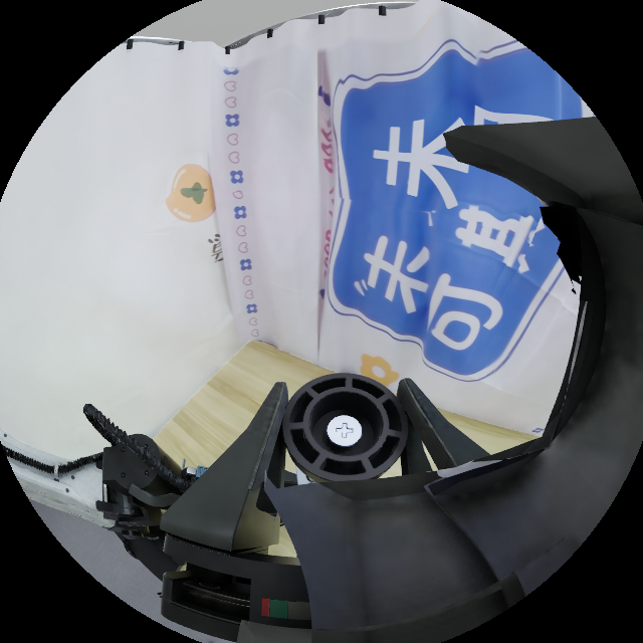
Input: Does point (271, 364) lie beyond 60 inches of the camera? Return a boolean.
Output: False
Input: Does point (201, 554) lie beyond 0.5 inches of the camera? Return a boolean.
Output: True
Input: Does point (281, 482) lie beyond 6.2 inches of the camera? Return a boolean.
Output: False
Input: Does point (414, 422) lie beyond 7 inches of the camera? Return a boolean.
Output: False
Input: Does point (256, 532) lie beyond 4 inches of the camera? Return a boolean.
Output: False
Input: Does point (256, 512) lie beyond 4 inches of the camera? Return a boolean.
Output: False
